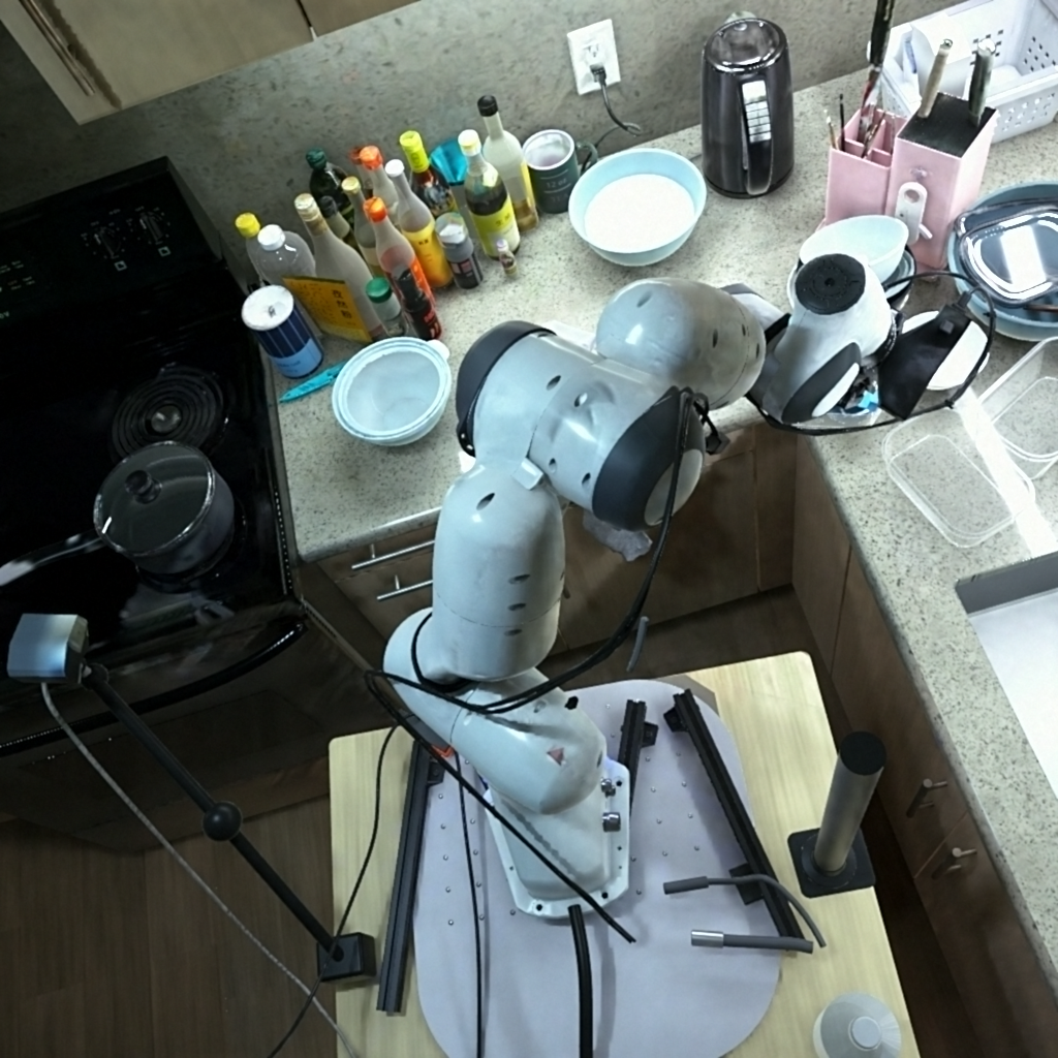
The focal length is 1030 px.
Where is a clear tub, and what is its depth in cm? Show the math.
Location: (964, 462)
Edges: (918, 508), (990, 442)
Apparent size = sqrt((990 - 918)**2 + (508 - 442)**2) = 98 px
Real size ~ 12.9 cm
Depth = focal length * real size / apparent size = 1030 * 12.9 / 98 = 135.6 cm
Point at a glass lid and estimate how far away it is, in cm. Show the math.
Location: (130, 496)
Edges: (107, 545), (201, 451)
Apparent size = sqrt((201 - 107)**2 + (545 - 451)**2) = 133 px
Real size ~ 18.9 cm
Depth = focal length * real size / apparent size = 1030 * 18.9 / 133 = 146.4 cm
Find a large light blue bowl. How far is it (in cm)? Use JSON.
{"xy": [621, 162], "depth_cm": 170.6}
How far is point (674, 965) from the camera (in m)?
1.215
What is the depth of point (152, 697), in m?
1.541
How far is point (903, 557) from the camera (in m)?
1.390
